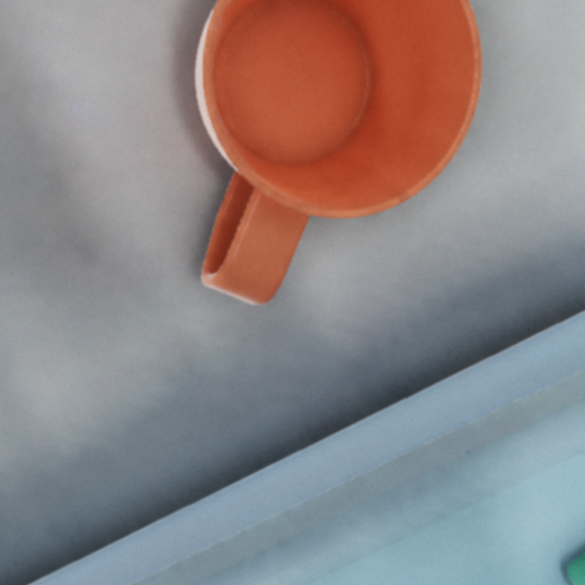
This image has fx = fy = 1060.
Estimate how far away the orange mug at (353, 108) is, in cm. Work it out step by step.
True size ≈ 5.5 cm
Opposite edges: (200, 113), (477, 104)
Apparent size = √((477 - 200)² + (113 - 104)²) = 277 px
Depth = focal length · true size / apparent size = 1060 · 5.5 / 277 = 21.0 cm
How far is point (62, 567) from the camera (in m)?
0.246
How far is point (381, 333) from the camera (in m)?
0.251
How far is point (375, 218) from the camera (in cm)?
24.6
